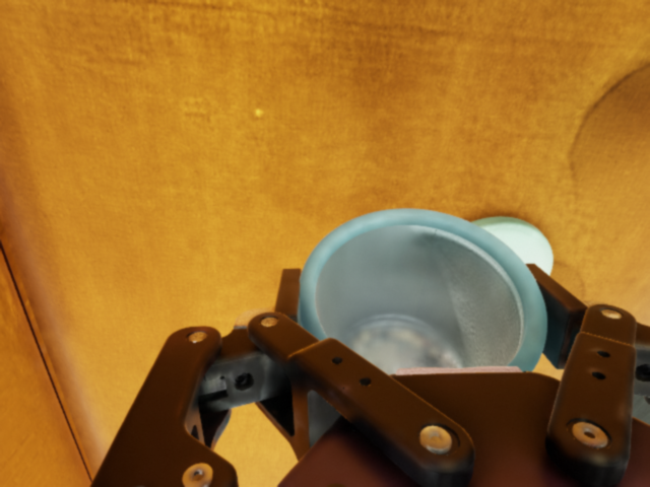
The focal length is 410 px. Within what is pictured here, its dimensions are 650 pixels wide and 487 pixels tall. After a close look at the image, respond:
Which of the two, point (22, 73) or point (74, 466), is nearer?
point (22, 73)

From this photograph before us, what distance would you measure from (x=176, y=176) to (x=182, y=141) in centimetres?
2.2

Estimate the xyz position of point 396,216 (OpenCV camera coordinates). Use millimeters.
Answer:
(29, -11, 165)

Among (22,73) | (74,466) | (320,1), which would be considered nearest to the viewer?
(320,1)

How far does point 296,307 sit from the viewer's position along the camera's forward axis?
12.7 cm

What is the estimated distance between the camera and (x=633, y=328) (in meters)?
0.107

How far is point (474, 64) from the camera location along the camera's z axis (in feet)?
0.661

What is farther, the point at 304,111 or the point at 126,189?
the point at 126,189

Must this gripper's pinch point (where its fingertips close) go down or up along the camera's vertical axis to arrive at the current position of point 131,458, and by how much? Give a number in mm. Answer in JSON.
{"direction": "down", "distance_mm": 23}

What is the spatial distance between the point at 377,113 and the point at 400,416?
0.169 meters

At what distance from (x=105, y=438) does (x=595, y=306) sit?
449mm

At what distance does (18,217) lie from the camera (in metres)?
0.262

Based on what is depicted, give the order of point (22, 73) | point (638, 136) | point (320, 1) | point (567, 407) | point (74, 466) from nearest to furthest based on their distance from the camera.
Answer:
1. point (567, 407)
2. point (320, 1)
3. point (22, 73)
4. point (638, 136)
5. point (74, 466)

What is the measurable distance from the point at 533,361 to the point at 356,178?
0.139 metres

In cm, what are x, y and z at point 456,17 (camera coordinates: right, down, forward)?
(6.0, -10.4, 18.9)

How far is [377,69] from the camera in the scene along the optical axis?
199mm

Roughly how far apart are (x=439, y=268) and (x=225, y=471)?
5.27 inches

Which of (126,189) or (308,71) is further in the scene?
(126,189)

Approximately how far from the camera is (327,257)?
155 millimetres

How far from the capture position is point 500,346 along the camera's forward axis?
0.522 feet

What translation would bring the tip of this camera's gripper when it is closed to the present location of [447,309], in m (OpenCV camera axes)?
(0.026, 0.018, 0.024)

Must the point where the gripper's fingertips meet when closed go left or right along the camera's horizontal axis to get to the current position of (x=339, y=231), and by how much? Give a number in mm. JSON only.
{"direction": "left", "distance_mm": 26}

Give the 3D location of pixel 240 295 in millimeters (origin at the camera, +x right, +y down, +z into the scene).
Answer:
(-59, 36, 284)

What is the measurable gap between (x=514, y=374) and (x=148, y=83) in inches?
7.79

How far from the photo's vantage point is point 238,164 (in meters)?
0.224

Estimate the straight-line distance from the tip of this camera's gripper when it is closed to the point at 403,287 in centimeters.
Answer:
2.9

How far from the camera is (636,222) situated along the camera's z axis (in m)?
0.265
